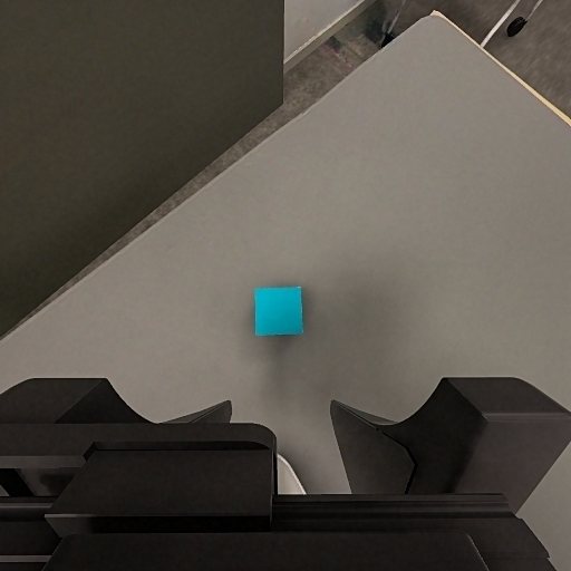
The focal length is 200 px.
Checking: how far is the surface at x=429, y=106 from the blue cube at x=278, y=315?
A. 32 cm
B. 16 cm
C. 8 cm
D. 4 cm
A.
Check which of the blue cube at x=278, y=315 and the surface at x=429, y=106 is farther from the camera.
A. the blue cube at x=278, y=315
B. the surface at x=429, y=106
B.
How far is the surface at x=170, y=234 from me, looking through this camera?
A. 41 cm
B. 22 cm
B.
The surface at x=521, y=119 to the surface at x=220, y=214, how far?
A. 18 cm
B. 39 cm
B.
